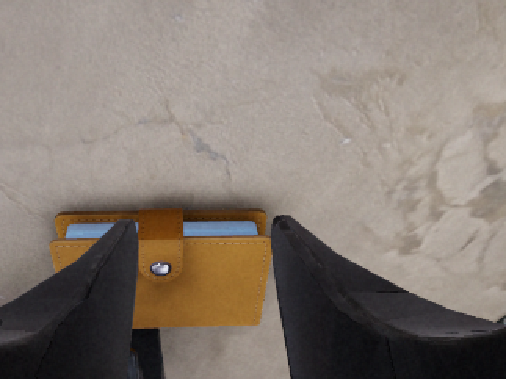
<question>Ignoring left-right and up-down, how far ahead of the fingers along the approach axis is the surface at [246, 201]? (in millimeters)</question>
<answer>59 mm from the fingertips.</answer>
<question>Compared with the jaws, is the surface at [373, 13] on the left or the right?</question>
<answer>Right!</answer>
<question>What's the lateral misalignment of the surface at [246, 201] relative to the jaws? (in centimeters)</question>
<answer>I'd say 2.3 cm to the right.</answer>
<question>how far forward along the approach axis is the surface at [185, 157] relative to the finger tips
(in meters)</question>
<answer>0.065 m from the fingertips.</answer>
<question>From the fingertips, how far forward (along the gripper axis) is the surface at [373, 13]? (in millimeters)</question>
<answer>Approximately 83 mm.</answer>
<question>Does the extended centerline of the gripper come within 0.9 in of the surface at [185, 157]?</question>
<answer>nope</answer>
